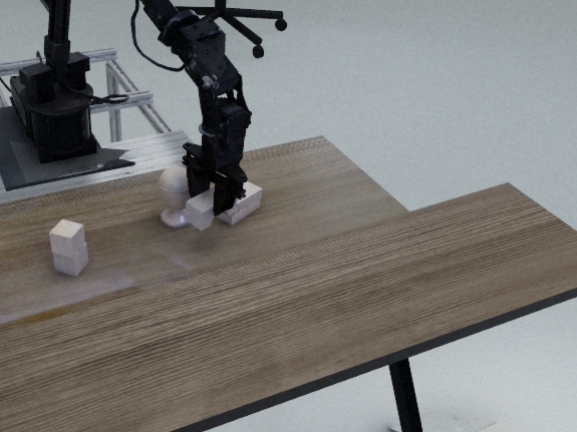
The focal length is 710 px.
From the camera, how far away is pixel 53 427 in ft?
1.65

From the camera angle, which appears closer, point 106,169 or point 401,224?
point 401,224

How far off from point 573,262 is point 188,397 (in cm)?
40.7

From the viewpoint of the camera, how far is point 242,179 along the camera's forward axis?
81.3cm

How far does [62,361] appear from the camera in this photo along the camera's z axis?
55.3cm

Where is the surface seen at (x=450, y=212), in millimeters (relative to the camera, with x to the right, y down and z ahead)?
(169, -3, 770)

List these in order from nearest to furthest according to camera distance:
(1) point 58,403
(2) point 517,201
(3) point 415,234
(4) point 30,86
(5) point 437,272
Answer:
(1) point 58,403 < (5) point 437,272 < (3) point 415,234 < (2) point 517,201 < (4) point 30,86

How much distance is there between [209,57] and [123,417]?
403 mm

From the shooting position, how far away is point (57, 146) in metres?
1.02

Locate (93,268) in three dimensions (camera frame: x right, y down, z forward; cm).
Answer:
(-23.7, 6.4, 85.0)

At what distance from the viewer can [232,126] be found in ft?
2.55

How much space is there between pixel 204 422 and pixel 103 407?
0.08 m

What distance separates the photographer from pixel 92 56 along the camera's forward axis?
138.0 cm

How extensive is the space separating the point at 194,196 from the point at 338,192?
245 millimetres

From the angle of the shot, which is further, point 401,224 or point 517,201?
point 517,201

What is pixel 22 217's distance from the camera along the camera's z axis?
920 millimetres

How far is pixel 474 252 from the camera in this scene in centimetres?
71.8
